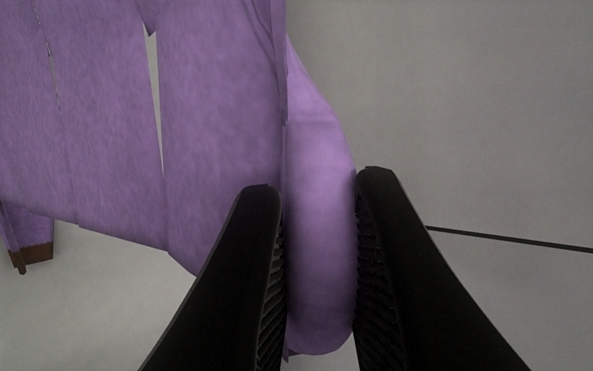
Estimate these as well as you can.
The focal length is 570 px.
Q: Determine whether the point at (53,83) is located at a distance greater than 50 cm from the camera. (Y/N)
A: N.
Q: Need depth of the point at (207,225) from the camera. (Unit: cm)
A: 14.3 cm.
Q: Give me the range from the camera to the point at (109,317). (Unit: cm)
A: 48.0 cm.
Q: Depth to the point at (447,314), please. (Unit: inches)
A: 2.5 in.
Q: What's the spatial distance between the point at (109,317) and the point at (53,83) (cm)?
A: 30.4 cm.
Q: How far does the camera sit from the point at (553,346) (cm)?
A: 41.2 cm.
